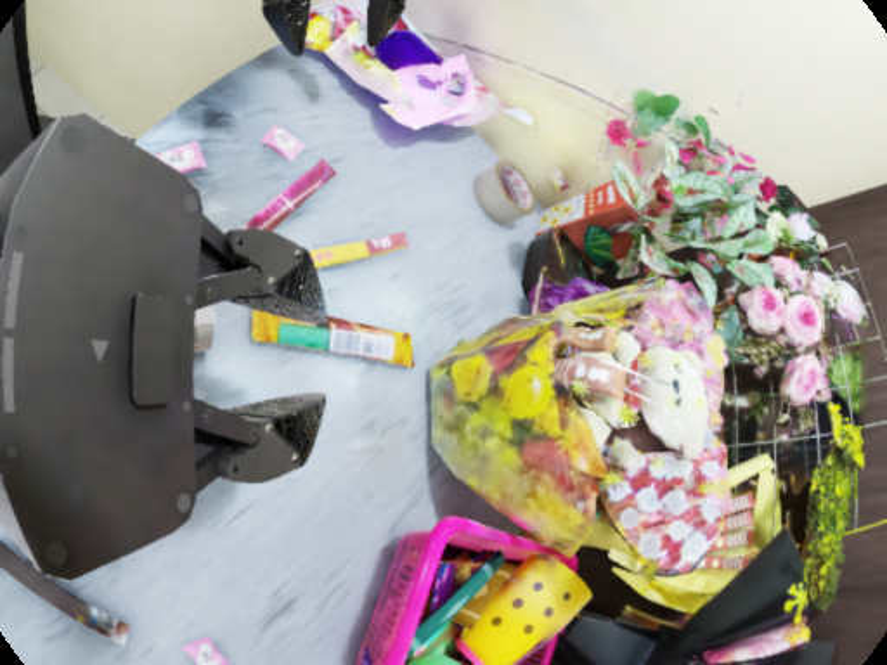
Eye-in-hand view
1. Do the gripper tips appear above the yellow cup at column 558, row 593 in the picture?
Yep.
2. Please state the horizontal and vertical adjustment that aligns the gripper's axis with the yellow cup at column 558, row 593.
Right 168mm, down 232mm.
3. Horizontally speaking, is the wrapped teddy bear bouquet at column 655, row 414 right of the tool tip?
Yep.
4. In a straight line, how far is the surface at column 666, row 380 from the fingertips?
253mm.
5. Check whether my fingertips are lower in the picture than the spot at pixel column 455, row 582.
Nope.
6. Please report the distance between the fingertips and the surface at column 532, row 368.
164mm.
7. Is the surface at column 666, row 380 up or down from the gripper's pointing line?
Down.
